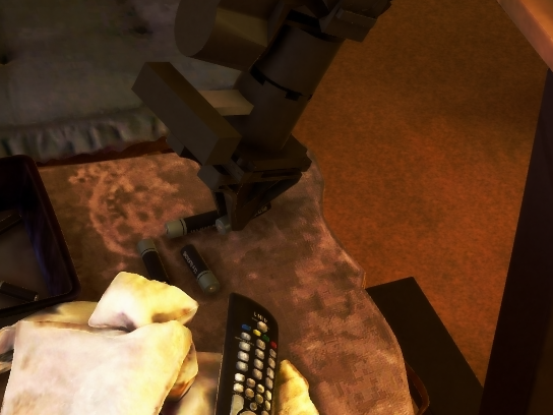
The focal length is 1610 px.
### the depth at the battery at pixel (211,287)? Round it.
Around 1.3 m

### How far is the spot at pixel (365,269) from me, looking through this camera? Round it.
Around 2.1 m

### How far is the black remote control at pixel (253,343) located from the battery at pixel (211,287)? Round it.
Around 0.1 m

